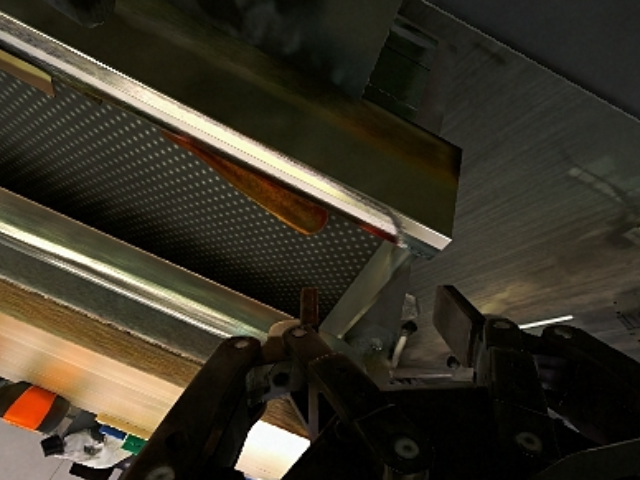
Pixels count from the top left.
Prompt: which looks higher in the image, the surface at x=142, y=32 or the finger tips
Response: the surface at x=142, y=32

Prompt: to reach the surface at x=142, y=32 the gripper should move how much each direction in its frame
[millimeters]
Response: left by 99 millimeters, then up by 116 millimeters, then forward by 33 millimeters

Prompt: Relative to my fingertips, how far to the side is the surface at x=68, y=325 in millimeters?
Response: left by 180 millimeters

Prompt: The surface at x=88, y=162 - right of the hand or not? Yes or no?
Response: no

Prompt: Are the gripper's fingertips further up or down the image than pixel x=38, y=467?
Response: up

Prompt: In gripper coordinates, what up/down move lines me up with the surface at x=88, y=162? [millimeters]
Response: up by 57 millimeters

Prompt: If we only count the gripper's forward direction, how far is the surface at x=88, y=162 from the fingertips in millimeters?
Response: around 141 millimeters

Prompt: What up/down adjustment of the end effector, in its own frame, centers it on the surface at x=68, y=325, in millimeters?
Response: down by 31 millimeters

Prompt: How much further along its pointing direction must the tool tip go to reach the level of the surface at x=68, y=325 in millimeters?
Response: around 43 millimeters

